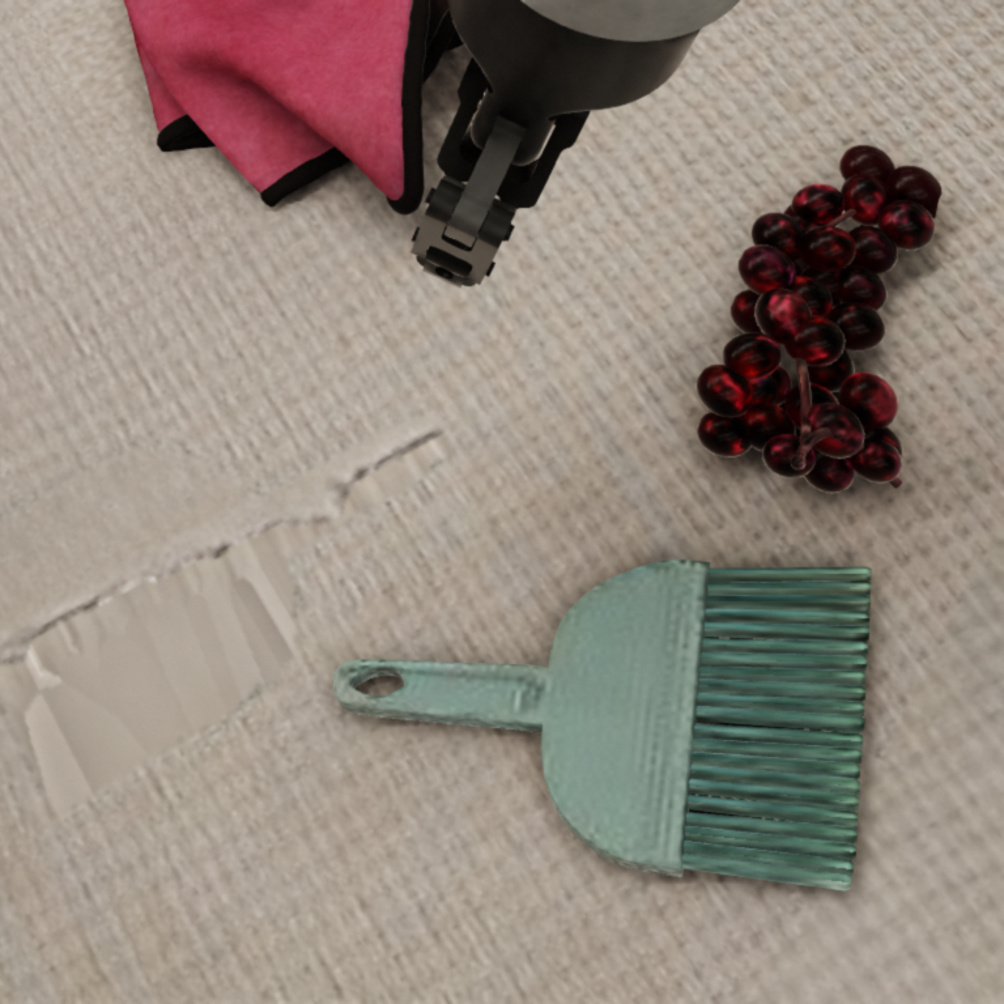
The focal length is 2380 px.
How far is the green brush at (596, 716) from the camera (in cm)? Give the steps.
Real span ~ 18.3 cm
Opposite edges: (338, 704), (864, 729)
Apparent span = sqrt((864 - 338)**2 + (729 - 704)**2) = 527 px
Distance = focal length * real span / apparent span = 2380 * 18.3 / 527 = 82.6 cm
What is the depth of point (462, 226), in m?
0.696
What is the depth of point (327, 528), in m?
0.895
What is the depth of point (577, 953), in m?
0.798
